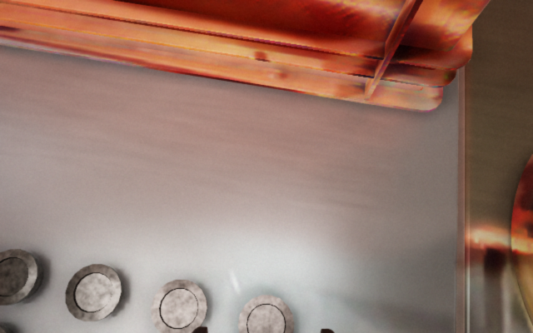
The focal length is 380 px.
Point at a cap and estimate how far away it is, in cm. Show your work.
Position in the image: (184, 295)
Endpoints: (151, 306), (207, 306)
Size in the image = 207 - 151 = 56 px
Physical size ≈ 2.4 cm
Distance = focal length * physical size / size in the image = 380 * 2.4 / 56 = 16.3 cm
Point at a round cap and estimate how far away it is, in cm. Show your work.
Position in the image: (88, 300)
Endpoints: (64, 292), (124, 292)
Size in the image = 124 - 64 = 60 px
Physical size ≈ 2.5 cm
Distance = focal length * physical size / size in the image = 380 * 2.5 / 60 = 15.8 cm
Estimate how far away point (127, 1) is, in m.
0.18
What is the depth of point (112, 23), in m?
0.19
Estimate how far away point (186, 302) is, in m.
0.17
